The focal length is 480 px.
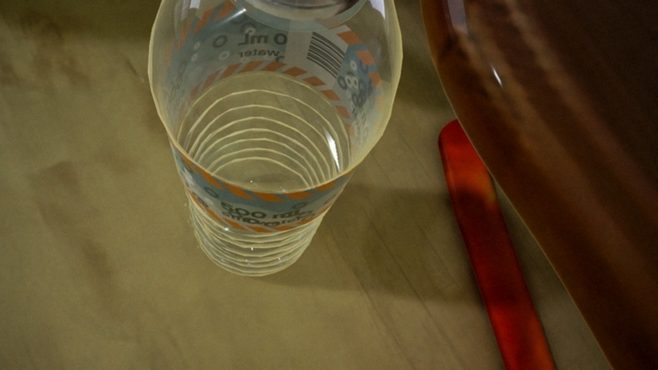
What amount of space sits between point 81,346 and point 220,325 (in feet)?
0.207

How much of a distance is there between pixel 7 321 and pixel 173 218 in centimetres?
8.6

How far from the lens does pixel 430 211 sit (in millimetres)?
279

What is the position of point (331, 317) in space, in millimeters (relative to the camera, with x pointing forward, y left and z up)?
(248, -1, -69)

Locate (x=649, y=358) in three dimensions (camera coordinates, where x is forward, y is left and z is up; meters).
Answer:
(0.122, -0.082, -0.044)

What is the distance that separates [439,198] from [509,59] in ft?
0.501

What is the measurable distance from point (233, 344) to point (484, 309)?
0.137 meters

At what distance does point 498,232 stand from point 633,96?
15.2 cm

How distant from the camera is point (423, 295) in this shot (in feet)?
0.856

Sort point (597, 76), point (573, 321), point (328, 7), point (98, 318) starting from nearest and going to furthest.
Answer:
point (328, 7)
point (597, 76)
point (98, 318)
point (573, 321)

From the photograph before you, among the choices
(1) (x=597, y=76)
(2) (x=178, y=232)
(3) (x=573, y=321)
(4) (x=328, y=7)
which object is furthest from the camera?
(3) (x=573, y=321)

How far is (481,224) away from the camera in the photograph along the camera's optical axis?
10.72 inches

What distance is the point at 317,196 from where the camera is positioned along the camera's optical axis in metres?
0.131

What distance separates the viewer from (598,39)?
0.442ft

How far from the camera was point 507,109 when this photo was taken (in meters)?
0.136

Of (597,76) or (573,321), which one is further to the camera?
(573,321)

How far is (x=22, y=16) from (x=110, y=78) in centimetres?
6.3

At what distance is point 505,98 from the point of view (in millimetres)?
136

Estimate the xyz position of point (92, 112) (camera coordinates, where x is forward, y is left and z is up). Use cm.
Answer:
(26.1, 13.0, 4.0)

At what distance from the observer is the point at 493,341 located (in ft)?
0.851

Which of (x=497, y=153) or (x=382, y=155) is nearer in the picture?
(x=497, y=153)

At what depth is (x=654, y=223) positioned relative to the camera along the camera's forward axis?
0.405 feet
